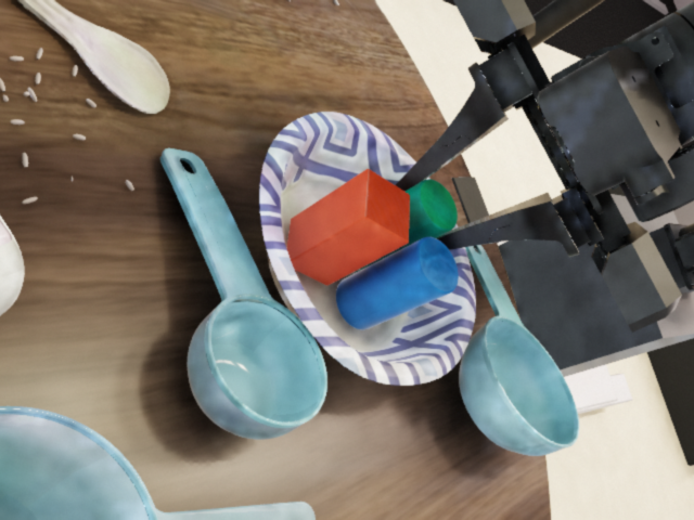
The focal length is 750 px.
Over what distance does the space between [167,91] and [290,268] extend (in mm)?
114

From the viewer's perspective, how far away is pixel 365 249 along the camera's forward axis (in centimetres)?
35.7

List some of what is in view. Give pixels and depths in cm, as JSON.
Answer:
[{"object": "blue block", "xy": [368, 309], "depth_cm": 37.7}, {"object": "small teal measuring cup", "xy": [249, 387], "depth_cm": 33.3}, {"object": "red-orange block", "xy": [336, 221], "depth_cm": 35.2}, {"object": "wooden spoon", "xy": [152, 87], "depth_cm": 36.2}]

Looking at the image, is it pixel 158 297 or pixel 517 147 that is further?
pixel 517 147

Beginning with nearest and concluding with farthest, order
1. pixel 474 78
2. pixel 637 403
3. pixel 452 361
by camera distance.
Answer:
pixel 474 78 → pixel 452 361 → pixel 637 403

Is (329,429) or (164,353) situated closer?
(164,353)

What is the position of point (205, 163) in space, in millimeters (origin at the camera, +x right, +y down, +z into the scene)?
(-70, -48, 369)

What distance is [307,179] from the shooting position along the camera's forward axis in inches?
15.92

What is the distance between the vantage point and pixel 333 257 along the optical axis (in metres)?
0.365

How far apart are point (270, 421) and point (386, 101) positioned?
0.274 metres

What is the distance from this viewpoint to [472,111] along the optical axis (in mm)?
356

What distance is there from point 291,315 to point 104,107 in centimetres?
12.8

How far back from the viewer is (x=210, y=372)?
11.27 inches

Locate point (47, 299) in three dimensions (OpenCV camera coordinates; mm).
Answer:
(-116, 15, 289)

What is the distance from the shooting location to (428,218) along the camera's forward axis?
1.213ft

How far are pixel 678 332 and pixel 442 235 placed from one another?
400 millimetres

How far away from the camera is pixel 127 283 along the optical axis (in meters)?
0.315

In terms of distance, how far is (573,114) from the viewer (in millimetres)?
289
